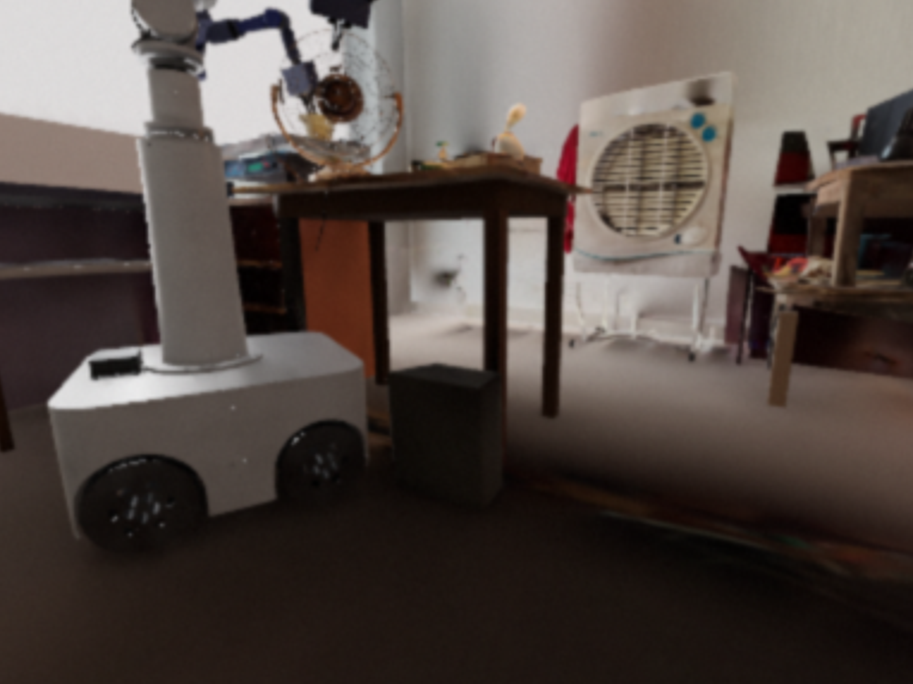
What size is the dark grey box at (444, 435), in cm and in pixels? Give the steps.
Actual size: about 32.1 cm
Edges: (444, 364), (444, 499)
Size in the image = 499 - 364 = 135 px
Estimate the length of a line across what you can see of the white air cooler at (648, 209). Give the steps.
Actual size: about 69.3 cm
Edges: (576, 203), (723, 217)
Size in the image = sqrt((723 - 576)^2 + (217 - 203)^2) = 148 px
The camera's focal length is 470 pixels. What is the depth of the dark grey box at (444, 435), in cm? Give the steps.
Depth = focal length * actual size / size in the image = 470 * 32.1 / 135 = 111.8 cm
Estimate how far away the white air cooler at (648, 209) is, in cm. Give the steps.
Depth = focal length * actual size / size in the image = 470 * 69.3 / 148 = 220.1 cm
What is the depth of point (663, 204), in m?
2.339
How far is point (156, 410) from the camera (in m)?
0.886
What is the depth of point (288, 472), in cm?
103.2
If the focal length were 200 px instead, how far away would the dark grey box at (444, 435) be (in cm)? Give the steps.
Depth = focal length * actual size / size in the image = 200 * 32.1 / 135 = 47.6 cm
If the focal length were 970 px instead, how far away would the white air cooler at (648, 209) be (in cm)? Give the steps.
Depth = focal length * actual size / size in the image = 970 * 69.3 / 148 = 454.2 cm
